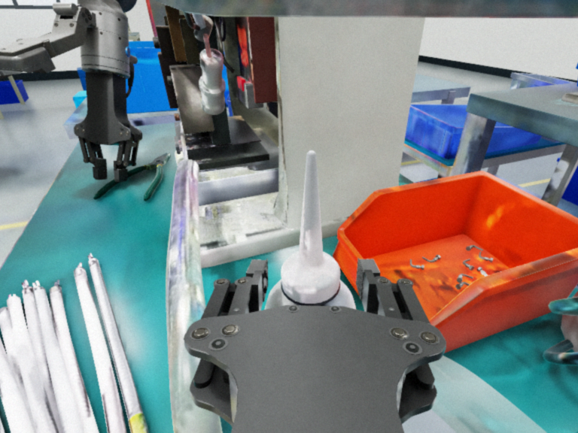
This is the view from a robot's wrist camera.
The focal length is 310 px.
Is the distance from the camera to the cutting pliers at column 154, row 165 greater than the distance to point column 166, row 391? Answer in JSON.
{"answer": true}
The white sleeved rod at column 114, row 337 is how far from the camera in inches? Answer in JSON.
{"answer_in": 10.0}
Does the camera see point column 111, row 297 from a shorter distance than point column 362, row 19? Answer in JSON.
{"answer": false}
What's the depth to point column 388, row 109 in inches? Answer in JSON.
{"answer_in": 12.4}
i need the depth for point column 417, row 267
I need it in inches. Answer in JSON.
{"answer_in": 12.2}
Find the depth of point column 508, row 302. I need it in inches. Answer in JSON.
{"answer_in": 8.8}
